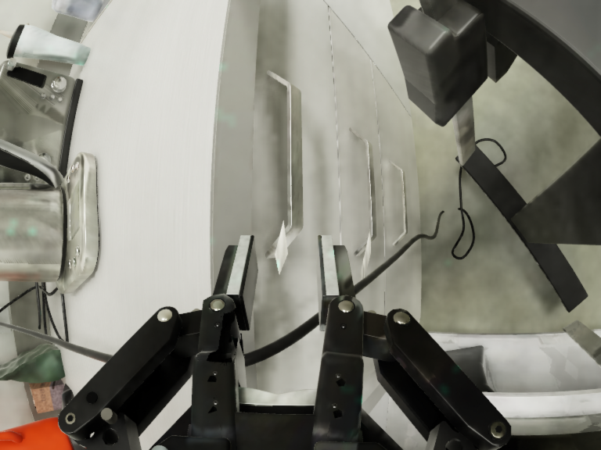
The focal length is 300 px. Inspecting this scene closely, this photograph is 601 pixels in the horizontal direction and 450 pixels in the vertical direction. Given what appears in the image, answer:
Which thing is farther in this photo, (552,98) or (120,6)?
(552,98)

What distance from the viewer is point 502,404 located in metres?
0.382

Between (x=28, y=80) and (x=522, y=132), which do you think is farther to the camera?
(x=522, y=132)

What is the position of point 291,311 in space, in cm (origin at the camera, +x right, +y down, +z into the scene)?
(-0.9, 8.4, 28.8)

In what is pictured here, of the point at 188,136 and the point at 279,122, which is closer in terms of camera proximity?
the point at 188,136

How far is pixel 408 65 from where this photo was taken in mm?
95

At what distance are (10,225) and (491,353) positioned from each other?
1084mm

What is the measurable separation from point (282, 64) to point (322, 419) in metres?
0.320

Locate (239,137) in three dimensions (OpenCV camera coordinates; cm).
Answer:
(-4.3, -6.1, 20.3)

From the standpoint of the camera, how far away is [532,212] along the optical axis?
42.9cm

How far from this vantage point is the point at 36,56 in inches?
14.24

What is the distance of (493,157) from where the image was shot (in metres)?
0.839

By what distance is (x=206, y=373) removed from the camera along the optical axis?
7.2cm

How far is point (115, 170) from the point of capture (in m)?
0.273

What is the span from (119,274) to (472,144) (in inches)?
12.89

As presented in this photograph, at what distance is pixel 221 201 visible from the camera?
7.41 inches

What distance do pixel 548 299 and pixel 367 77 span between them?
0.851 m
